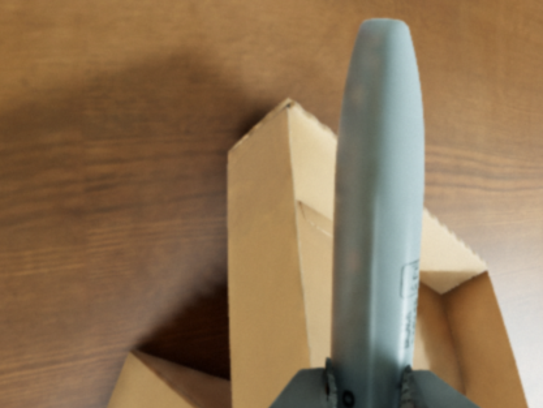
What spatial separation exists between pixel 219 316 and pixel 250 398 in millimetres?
109

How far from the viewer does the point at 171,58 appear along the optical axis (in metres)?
0.252

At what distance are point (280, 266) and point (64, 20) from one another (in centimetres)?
14.1

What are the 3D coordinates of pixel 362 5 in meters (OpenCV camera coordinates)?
(0.052, -0.119, 0.314)

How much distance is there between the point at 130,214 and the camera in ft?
0.818

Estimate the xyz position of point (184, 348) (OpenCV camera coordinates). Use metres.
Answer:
(-0.045, 0.072, 0.272)

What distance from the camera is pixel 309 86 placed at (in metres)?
0.299

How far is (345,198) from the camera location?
0.221 ft

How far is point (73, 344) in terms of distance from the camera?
0.238 metres

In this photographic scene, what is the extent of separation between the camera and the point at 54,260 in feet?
0.755

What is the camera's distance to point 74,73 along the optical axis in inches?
8.93

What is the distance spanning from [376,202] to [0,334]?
0.209 meters

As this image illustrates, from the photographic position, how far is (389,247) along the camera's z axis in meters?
0.066

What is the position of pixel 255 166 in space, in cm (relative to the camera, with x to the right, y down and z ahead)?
(-0.7, -1.6, 23.6)

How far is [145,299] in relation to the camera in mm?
257
